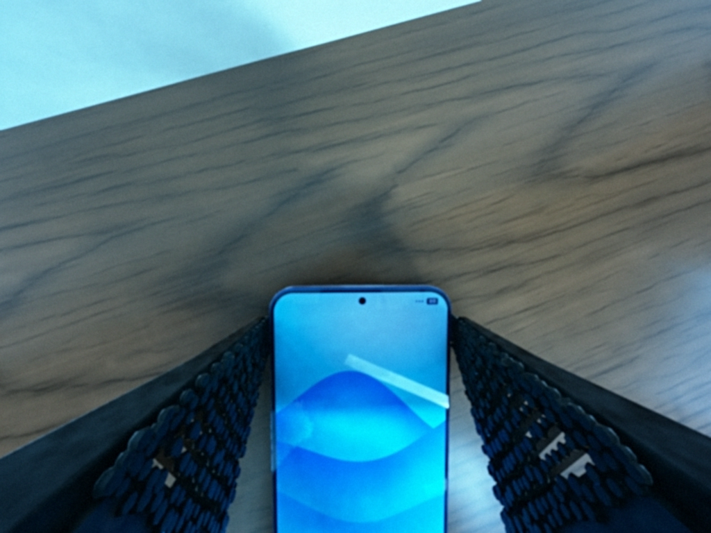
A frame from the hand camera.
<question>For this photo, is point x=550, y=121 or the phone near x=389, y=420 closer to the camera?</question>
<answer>the phone near x=389, y=420</answer>
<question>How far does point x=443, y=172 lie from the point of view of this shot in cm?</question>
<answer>12.0 centimeters</answer>
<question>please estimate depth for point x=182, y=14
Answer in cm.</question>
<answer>9.3 centimeters</answer>
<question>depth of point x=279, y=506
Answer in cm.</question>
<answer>9.0 centimeters</answer>
